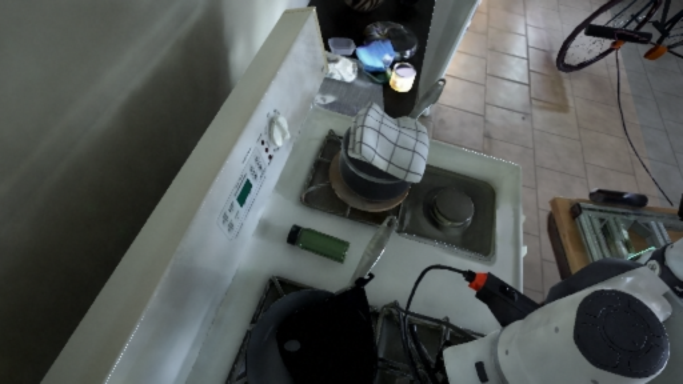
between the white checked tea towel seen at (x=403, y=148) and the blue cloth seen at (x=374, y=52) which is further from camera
the blue cloth

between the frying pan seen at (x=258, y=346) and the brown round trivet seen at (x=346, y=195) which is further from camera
the brown round trivet

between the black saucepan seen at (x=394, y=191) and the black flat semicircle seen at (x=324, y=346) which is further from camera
the black saucepan

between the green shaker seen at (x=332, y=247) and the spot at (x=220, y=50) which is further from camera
the spot at (x=220, y=50)

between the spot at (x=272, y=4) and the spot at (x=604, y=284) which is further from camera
the spot at (x=272, y=4)

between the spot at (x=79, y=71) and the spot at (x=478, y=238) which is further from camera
the spot at (x=478, y=238)

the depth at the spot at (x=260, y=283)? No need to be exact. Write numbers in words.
seventy-four centimetres

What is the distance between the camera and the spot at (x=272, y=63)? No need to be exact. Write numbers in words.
sixty-nine centimetres

